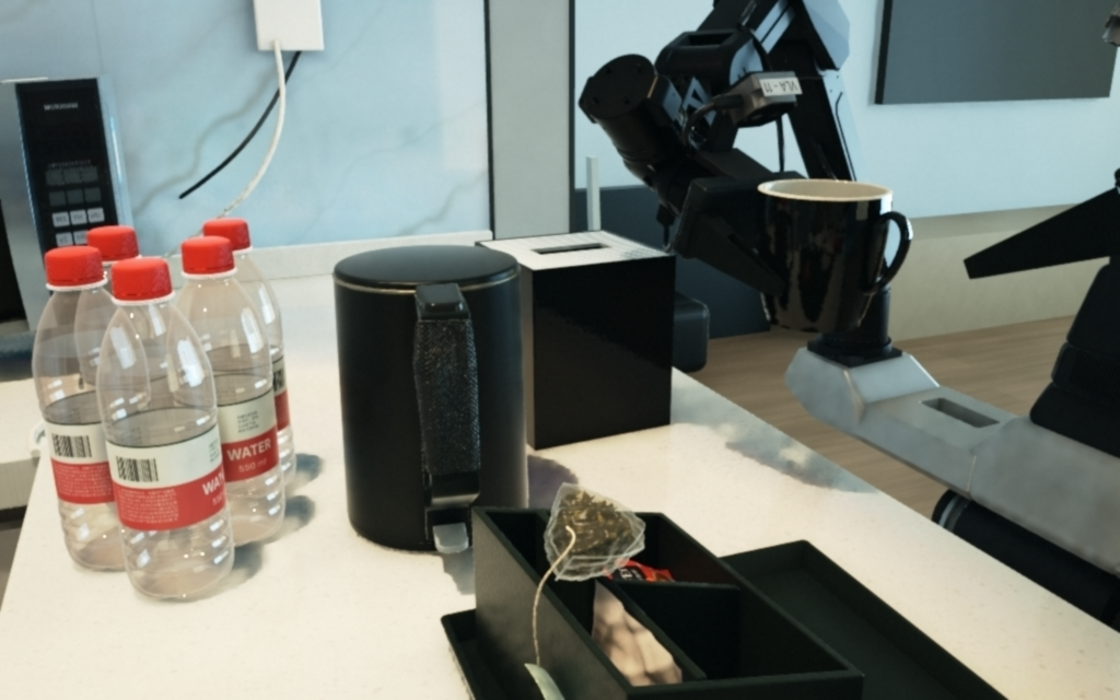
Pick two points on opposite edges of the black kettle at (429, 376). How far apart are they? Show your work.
Real span ≈ 20.1 cm
Endpoints: (425, 245), (436, 552)
Span in the image = √((436 − 425)² + (552 − 245)²) = 307 px
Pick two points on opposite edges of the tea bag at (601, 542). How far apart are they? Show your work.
Real span ≈ 4.1 cm
Endpoints: (546, 526), (636, 553)
Span in the image = √((636 − 546)² + (553 − 526)²) = 94 px
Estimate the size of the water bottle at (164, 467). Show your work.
Real span ≈ 17.7 cm
Endpoints: (144, 301), (181, 598)
Span in the image = √((181 − 144)² + (598 − 301)²) = 299 px
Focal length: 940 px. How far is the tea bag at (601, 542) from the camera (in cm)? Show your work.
Distance = focal length × real span / span in the image = 940 × 4.1 / 94 = 41.0 cm
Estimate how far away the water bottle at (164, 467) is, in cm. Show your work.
Distance = focal length × real span / span in the image = 940 × 17.7 / 299 = 55.6 cm
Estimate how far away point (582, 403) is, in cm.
77.4
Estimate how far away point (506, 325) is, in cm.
59.9
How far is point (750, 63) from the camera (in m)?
0.76
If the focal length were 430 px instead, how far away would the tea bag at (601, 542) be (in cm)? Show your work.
Distance = focal length × real span / span in the image = 430 × 4.1 / 94 = 18.8 cm
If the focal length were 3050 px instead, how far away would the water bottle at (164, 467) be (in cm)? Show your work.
Distance = focal length × real span / span in the image = 3050 × 17.7 / 299 = 180.6 cm
